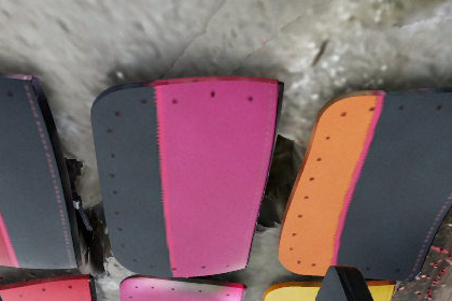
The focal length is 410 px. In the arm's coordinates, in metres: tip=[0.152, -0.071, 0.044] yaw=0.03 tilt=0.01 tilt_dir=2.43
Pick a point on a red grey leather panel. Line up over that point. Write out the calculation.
Red grey leather panel: at (12, 200)
Where the gripper would land: (161, 139)
Offset right in the image ≈ -0.064 m
Offset up in the image ≈ -0.033 m
Image right, in the arm's axes = (cos(yaw), sin(yaw)) = (cos(0.03), sin(0.03)) = (1.000, 0.030)
Image up, in the arm's axes = (-sin(yaw), cos(yaw)) = (-0.030, 1.000)
Move = offset right × image right + offset up × image up = -0.064 × (1.000, 0.030) + (-0.033) × (-0.030, 1.000) = (-0.063, -0.035) m
Target = tip + move = (0.152, -0.071) + (-0.063, -0.035) = (0.089, -0.106) m
Distance to move = √((-0.063)² + (-0.035)²) = 0.072 m
Lined up before the move (within 0.02 m)? 0.072 ≥ 0.02, so no
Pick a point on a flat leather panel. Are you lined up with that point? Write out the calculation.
Flat leather panel: at (410, 165)
Where the gripper would land: (161, 139)
Offset right in the image ≈ 0.102 m
Offset up in the image ≈ -0.016 m
Image right, in the arm's axes = (cos(yaw), sin(yaw)) = (cos(0.03), sin(0.03)) = (1.000, 0.030)
Image up, in the arm's axes = (-sin(yaw), cos(yaw)) = (-0.030, 1.000)
Move = offset right × image right + offset up × image up = 0.102 × (1.000, 0.030) + (-0.016) × (-0.030, 1.000) = (0.102, -0.013) m
Target = tip + move = (0.152, -0.071) + (0.102, -0.013) = (0.254, -0.084) m
Distance to move = √(0.102² + (-0.013)²) = 0.103 m
Lined up (within 0.02 m)? 0.103 ≥ 0.02, so no
